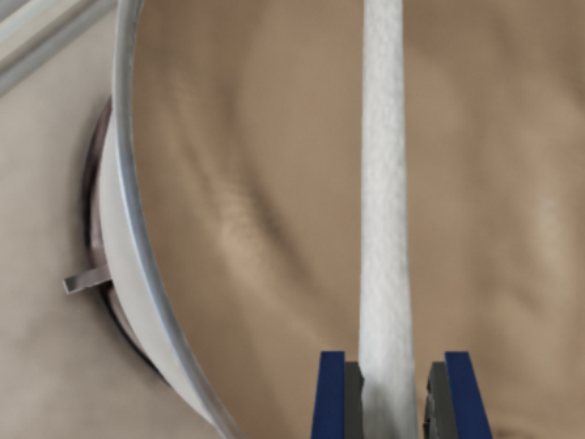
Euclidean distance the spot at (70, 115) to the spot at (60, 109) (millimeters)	5
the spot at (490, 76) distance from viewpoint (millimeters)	272
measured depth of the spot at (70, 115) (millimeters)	386
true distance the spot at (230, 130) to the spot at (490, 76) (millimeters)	93
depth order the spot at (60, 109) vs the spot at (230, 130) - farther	spot at (60, 109)
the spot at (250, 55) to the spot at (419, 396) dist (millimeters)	112
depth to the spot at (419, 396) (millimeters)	244
